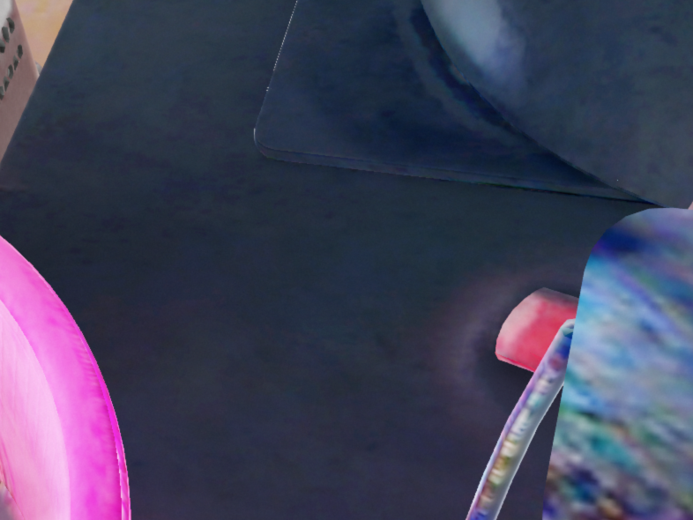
From this vantage point, how far off is point x=570, y=518?
A: 48 cm B: 24 cm
Answer: B: 24 cm
Tell me how far into the scene point x=603, y=299 sits, measured from the camera.
A: 15 cm B: 26 cm
Answer: B: 26 cm
In three-dimensional space, how far apart are point x=22, y=95 and point x=570, y=518?
A: 266 cm B: 60 cm C: 126 cm
Answer: C: 126 cm
